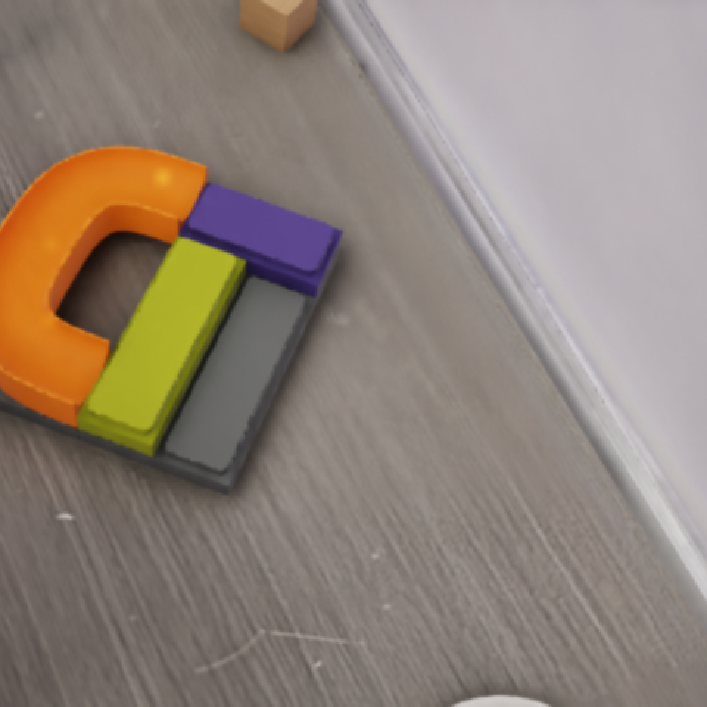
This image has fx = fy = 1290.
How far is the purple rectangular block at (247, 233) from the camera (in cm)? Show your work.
Real span ≈ 6.4 cm
Opposite edges: (190, 213), (331, 264)
Span in the image = sqrt((331 - 190)^2 + (264 - 213)^2) = 150 px
Depth = focal length * real span / span in the image = 1290 * 6.4 / 150 = 55.0 cm
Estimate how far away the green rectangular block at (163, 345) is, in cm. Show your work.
Real span ≈ 3.3 cm
Opposite edges: (126, 326), (199, 363)
Span in the image = sqrt((199 - 126)^2 + (363 - 326)^2) = 82 px
Depth = focal length * real span / span in the image = 1290 * 3.3 / 82 = 51.9 cm
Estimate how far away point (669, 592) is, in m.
0.517
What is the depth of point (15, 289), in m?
0.526
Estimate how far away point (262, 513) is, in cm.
51.0
